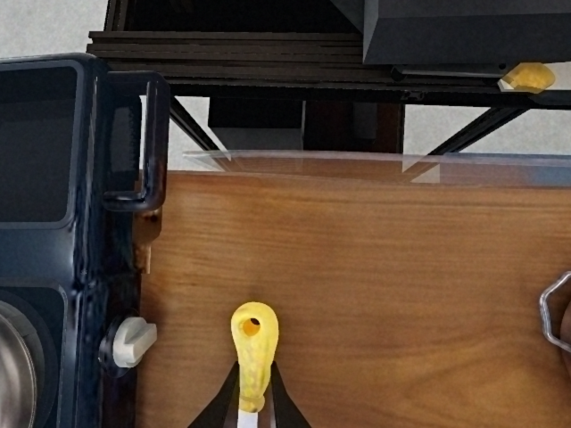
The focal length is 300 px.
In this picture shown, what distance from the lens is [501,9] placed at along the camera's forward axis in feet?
0.591

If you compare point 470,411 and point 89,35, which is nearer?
point 470,411

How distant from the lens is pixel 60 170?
18.9 cm

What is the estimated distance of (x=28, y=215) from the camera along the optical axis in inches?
7.40

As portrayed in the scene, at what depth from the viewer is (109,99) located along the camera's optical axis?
16.8 centimetres

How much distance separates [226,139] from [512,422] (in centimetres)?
51.8

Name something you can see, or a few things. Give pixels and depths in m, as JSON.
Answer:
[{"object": "stove knob", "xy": [135, 345], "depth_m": 0.158}, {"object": "yellow handled toy knife", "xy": [262, 350], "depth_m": 0.154}]

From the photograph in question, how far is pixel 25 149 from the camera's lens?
193 millimetres

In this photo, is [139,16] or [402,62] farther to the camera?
[139,16]

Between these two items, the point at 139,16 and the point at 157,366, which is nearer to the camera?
the point at 157,366

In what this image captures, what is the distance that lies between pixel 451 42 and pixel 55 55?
0.816 ft

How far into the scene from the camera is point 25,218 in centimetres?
18.8

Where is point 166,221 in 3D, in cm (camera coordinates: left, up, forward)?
(8.0, -0.5, 19.4)

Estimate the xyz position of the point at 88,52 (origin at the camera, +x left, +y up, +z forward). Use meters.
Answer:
(0.185, 0.152, 0.268)

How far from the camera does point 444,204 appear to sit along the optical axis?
0.607ft

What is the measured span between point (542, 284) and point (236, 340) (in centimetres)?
17.6

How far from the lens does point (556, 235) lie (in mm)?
180

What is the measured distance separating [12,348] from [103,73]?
0.151 metres
